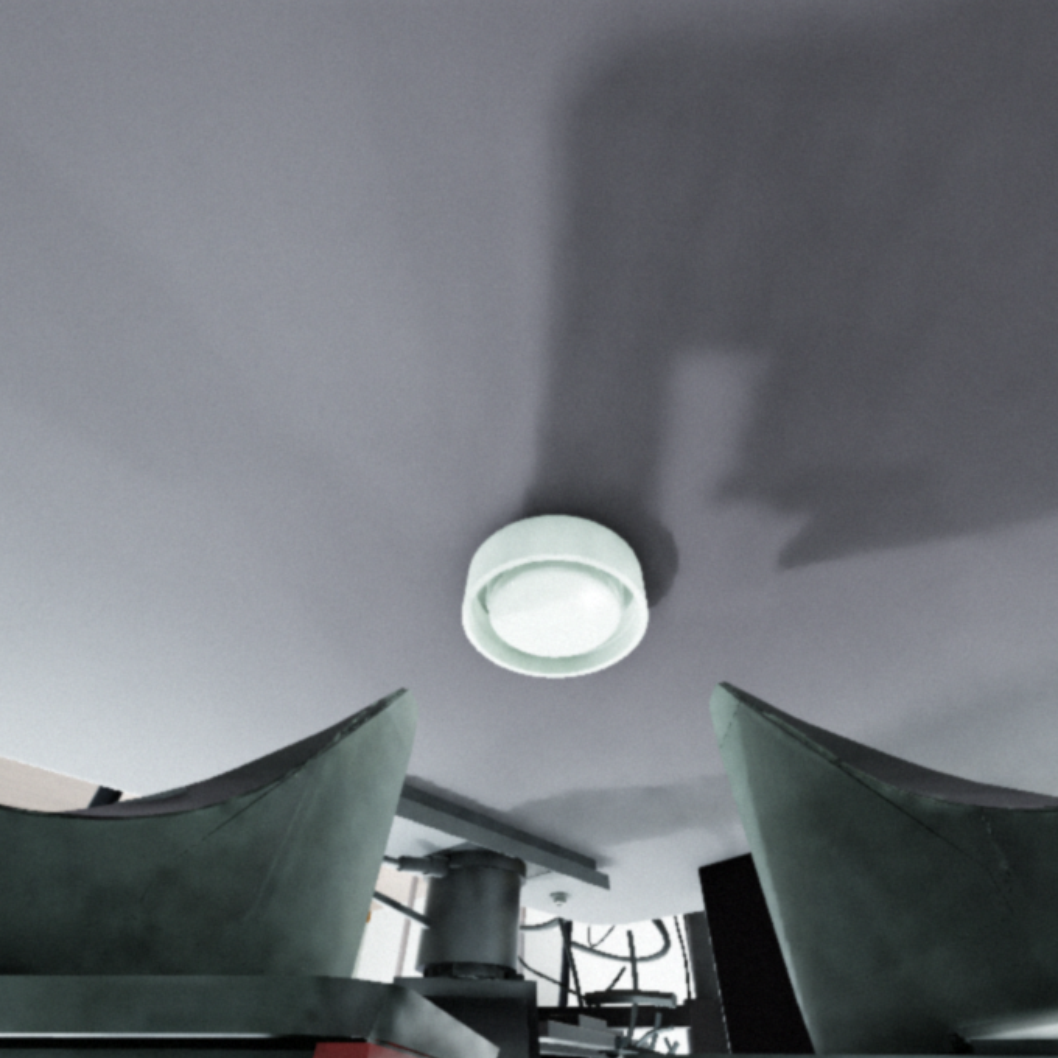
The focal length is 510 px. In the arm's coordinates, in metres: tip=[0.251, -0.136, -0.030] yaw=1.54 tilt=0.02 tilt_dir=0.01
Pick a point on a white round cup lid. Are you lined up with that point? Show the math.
White round cup lid: pixel (540, 576)
Where the gripper would land: (560, 605)
Error right in the image ≈ -0.006 m
Error up in the image ≈ 0.013 m
Image right, in the arm's axes = (cos(yaw), sin(yaw)) = (cos(1.54), sin(1.54)) = (0.031, 1.000)
Image up, in the arm's axes = (-sin(yaw), cos(yaw)) = (-1.000, 0.031)
Move = error right * image right + error up * image up = -0.006 * (0.031, 1.000) + 0.013 * (-1.000, 0.031) = (-0.013, -0.006) m
Goal = tip + move = (0.251, -0.136) + (-0.013, -0.006) = (0.238, -0.142) m
Length of the move = sqrt((-0.013)^2 + (-0.006)^2) = 0.014 m
Lined up (within 0.02 m)? 0.014 < 0.02, so yes
